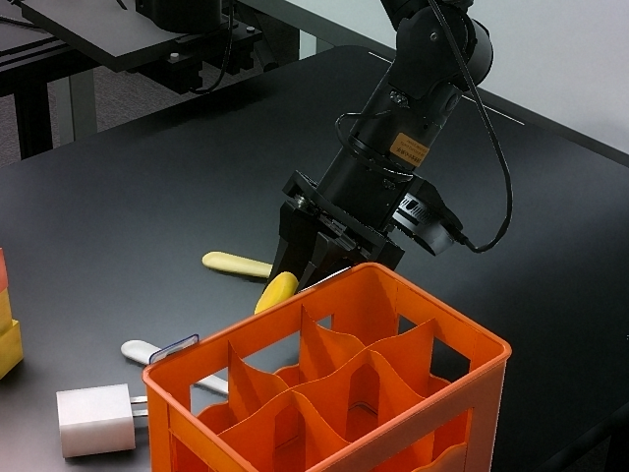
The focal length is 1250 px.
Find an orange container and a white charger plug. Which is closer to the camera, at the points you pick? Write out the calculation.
Orange container: at (376, 360), depth ≈ 77.5 cm
White charger plug: at (83, 416), depth ≈ 85.9 cm
Depths: 77.5 < 85.9
Answer: orange container
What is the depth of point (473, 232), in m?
1.126
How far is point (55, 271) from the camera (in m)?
1.054
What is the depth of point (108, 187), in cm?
117.3
